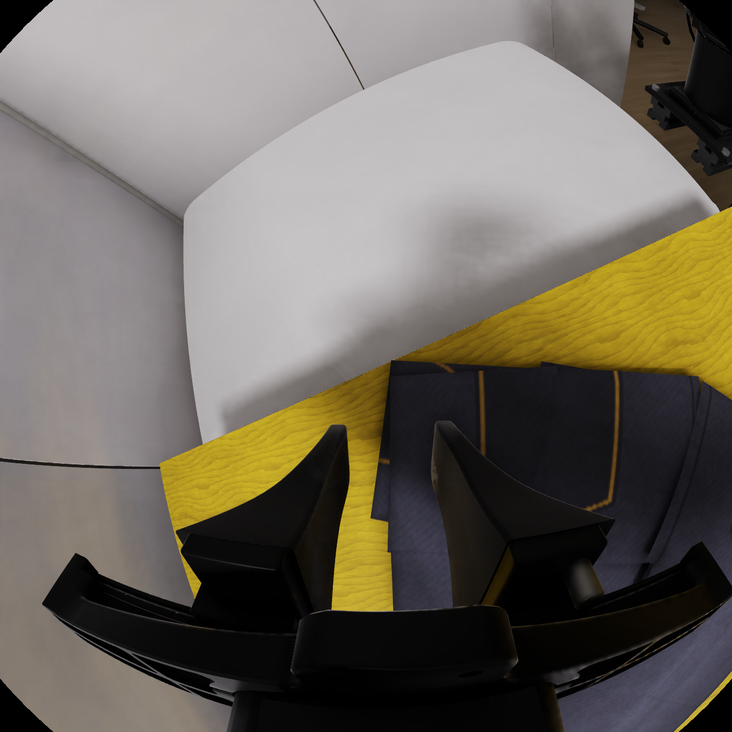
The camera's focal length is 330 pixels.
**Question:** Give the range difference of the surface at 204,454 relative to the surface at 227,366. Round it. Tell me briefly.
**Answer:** I'd say -5 inches.

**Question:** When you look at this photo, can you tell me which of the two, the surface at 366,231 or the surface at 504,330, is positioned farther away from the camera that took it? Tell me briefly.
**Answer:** The surface at 366,231, by depth.

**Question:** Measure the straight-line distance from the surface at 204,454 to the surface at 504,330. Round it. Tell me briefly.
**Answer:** Just about 8 inches.

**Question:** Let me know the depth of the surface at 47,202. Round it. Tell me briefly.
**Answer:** Its depth is about 9 inches.

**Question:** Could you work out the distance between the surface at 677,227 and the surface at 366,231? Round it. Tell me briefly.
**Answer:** Best guess: 12 inches.

